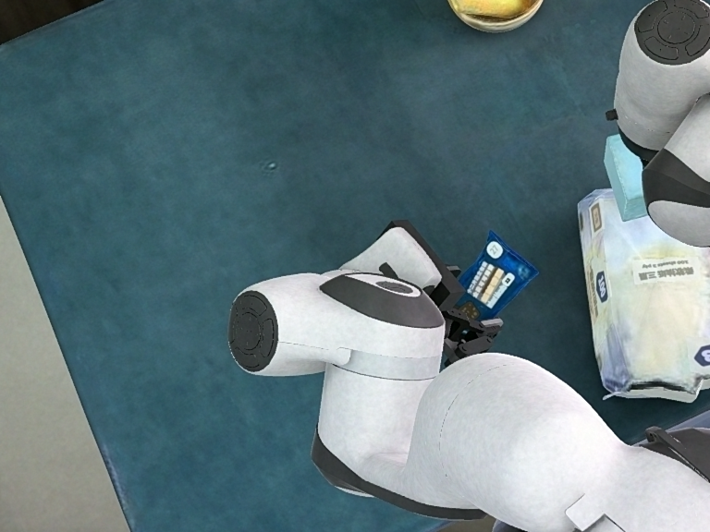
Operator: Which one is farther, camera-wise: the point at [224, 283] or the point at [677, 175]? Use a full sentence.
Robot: For the point at [224, 283] versus the point at [677, 175], the deeper object is the point at [224, 283].
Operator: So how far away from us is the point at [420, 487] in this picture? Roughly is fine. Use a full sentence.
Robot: The point at [420, 487] appears at a camera distance of 1.5 meters.
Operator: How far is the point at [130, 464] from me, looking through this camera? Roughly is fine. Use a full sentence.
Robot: From where the picture was taken, the point at [130, 464] is about 2.1 meters away.
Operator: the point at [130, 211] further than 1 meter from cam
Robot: Yep
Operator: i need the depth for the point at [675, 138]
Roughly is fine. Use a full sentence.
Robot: The distance between the lens and the point at [675, 138] is 1.7 meters.
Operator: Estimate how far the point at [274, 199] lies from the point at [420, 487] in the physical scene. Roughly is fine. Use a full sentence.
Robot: The point at [274, 199] lies at a distance from the point at [420, 487] of about 0.7 meters.
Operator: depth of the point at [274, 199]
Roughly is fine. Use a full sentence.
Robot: In this image, the depth of the point at [274, 199] is roughly 2.2 meters.
